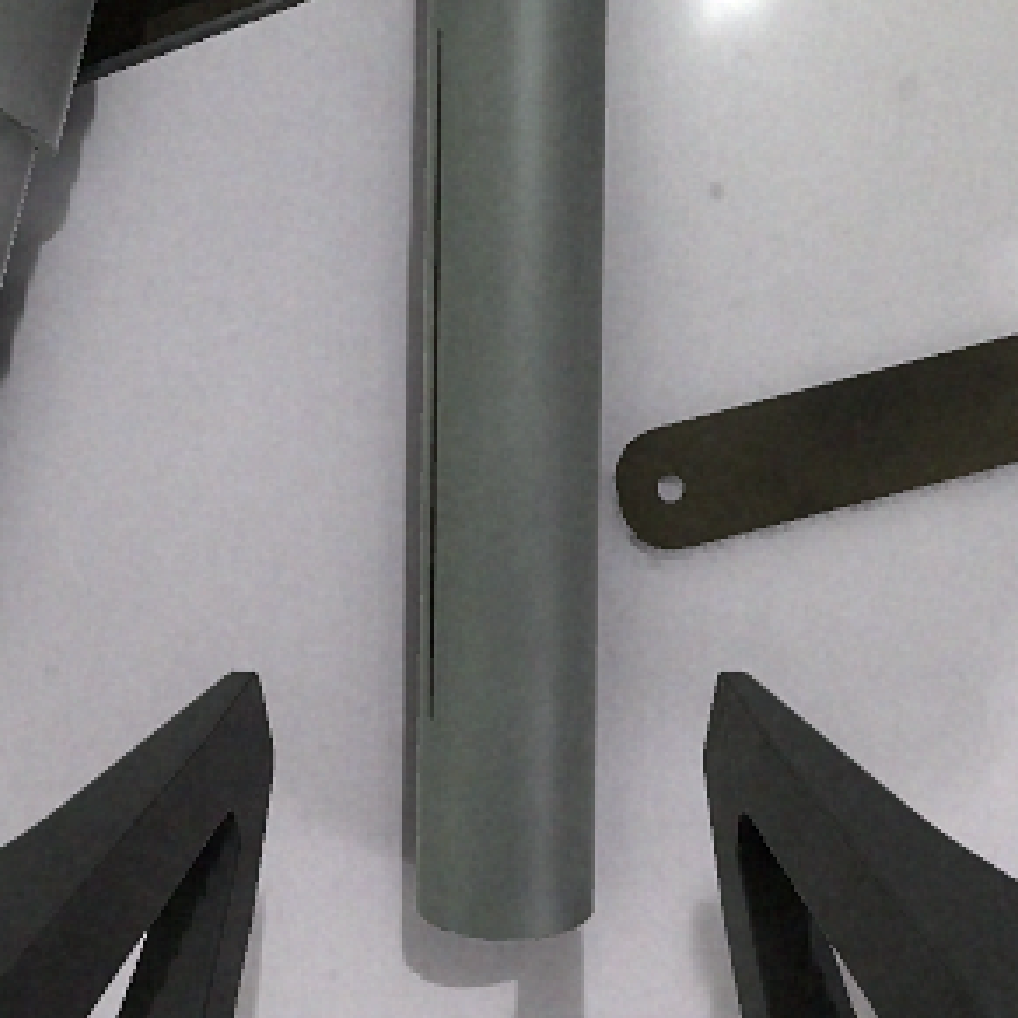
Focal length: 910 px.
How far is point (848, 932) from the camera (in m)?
0.064
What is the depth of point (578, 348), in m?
0.131
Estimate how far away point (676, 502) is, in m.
0.153
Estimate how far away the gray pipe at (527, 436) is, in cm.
13.4
